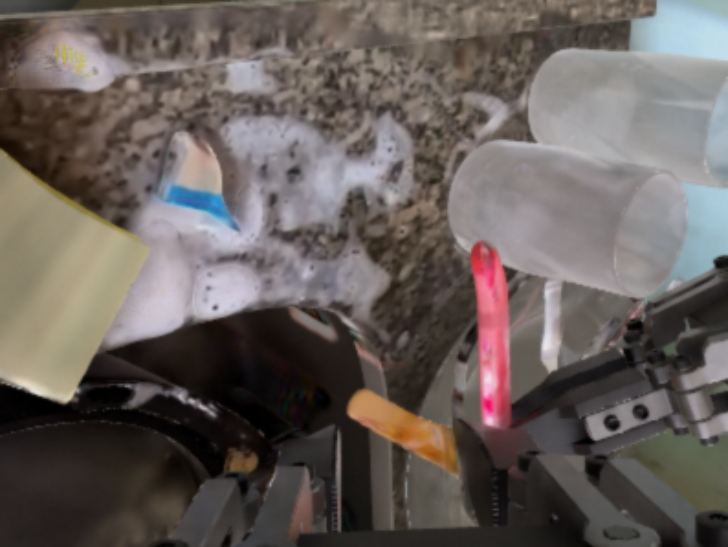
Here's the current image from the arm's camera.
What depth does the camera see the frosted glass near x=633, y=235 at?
17.5 inches

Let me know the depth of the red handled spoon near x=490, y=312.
10.9 inches

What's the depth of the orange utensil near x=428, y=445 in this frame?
17.9 inches

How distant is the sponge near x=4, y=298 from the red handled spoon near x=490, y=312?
6.9 inches

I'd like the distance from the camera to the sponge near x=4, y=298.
11.7 inches

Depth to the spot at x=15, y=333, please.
11.8 inches

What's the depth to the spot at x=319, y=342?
20.0 inches

